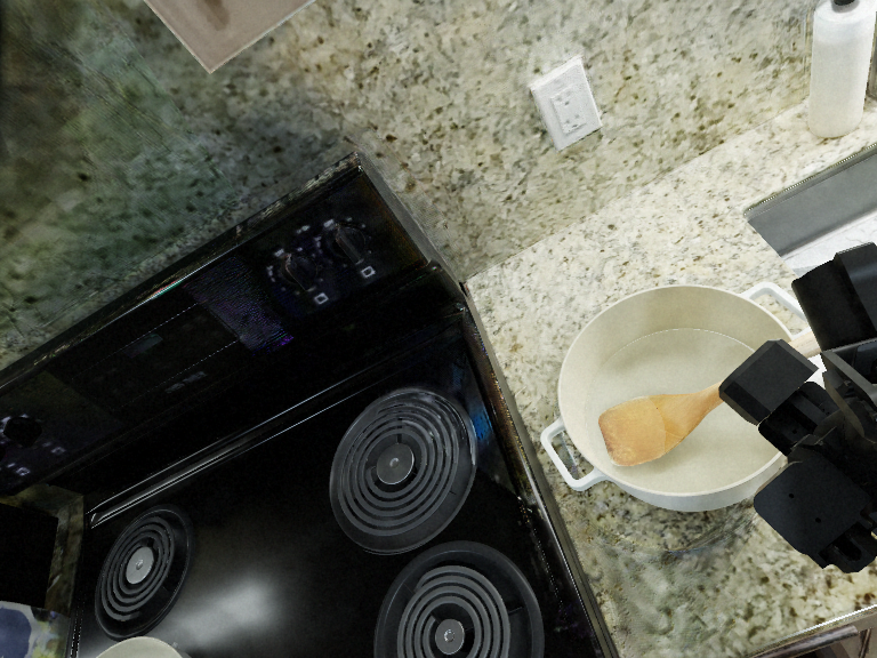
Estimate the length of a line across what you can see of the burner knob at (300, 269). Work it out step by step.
Physical size ≈ 4.3 cm
Edge pixels: (283, 261), (315, 277)
Apparent size = sqrt((315 - 283)^2 + (277 - 261)^2) = 36 px
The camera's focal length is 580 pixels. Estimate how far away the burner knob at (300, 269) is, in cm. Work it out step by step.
Distance = focal length * physical size / apparent size = 580 * 4.3 / 36 = 69.3 cm
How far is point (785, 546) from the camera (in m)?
0.592
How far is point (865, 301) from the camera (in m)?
0.323
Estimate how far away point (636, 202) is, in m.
0.896
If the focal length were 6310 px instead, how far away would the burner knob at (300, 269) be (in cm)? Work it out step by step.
Distance = focal length * physical size / apparent size = 6310 * 4.3 / 36 = 753.7 cm
